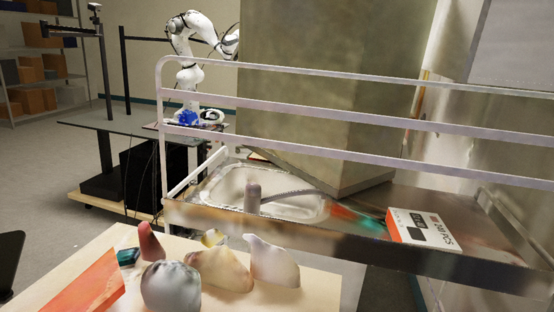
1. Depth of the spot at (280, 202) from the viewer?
1350 mm
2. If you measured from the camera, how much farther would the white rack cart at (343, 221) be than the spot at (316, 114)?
272 mm
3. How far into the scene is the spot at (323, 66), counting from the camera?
1077 mm
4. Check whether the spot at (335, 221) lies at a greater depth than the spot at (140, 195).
no
